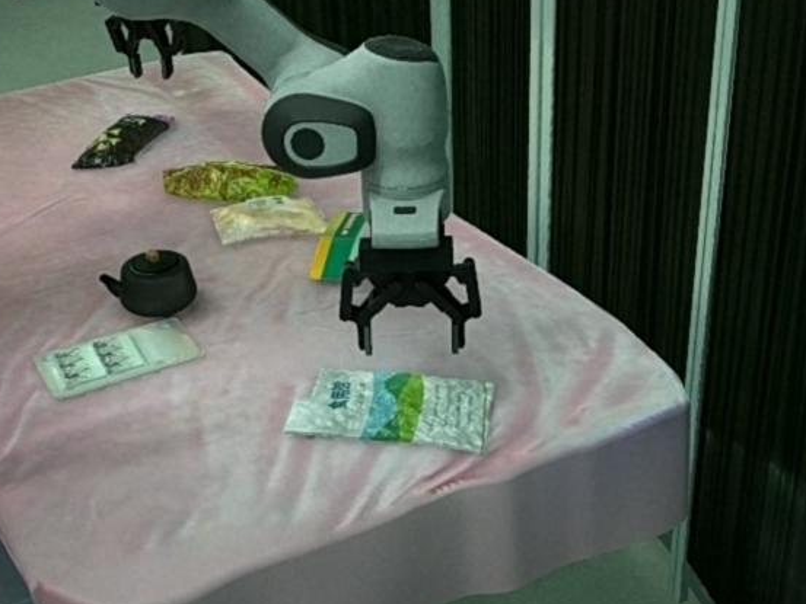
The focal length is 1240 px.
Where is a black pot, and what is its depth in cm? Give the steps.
Position in the image: (158, 290)
Edge pixels: (121, 301), (190, 266)
Apparent size = sqrt((190 - 121)**2 + (301 - 266)**2) = 77 px
Actual size ~ 9.6 cm
Distance from the camera = focal length * actual size / apparent size = 1240 * 9.6 / 77 = 154.6 cm
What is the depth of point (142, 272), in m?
1.535
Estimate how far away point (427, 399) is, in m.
1.334
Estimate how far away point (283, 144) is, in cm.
116.9
